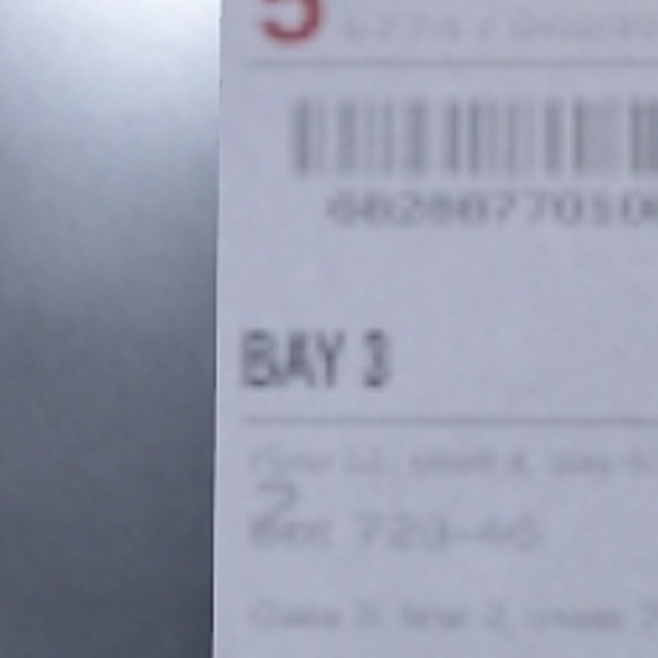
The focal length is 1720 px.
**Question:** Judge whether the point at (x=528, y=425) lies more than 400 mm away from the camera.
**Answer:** no

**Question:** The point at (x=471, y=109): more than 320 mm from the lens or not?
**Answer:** no

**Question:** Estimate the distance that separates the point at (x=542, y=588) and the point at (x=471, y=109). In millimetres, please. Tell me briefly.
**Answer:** The straight-line distance between the point at (x=542, y=588) and the point at (x=471, y=109) is 51 mm.

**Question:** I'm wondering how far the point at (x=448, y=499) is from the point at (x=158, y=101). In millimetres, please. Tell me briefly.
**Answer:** Going straight from the point at (x=158, y=101) to the point at (x=448, y=499) covers 53 mm.

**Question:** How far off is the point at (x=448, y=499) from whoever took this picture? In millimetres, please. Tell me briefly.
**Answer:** Relative to the camera, the point at (x=448, y=499) sits at a depth of 179 mm.

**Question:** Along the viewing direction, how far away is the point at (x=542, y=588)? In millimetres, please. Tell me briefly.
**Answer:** Seen from the camera, the point at (x=542, y=588) lies at a depth of 177 mm.

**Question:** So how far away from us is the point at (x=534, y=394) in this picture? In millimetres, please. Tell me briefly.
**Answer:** The camera sees the point at (x=534, y=394) at a depth of 179 mm.

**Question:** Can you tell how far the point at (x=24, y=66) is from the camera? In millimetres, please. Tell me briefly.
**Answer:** The point at (x=24, y=66) has a depth from the camera of 189 mm.

